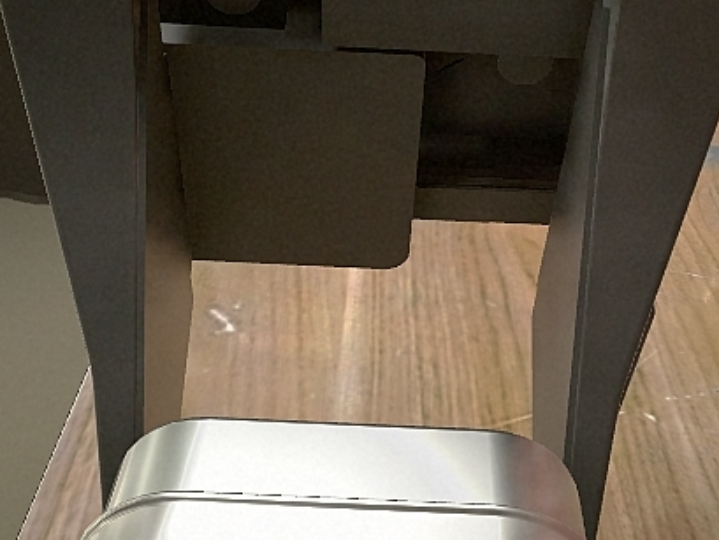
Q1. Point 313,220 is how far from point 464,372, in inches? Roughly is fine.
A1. 12in.

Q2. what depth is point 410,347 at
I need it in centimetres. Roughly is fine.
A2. 50cm.

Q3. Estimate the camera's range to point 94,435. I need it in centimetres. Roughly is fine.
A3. 45cm.

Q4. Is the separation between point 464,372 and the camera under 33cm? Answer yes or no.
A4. No.

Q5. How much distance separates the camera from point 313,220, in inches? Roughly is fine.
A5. 8in.

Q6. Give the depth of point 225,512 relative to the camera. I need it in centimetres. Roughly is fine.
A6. 12cm.

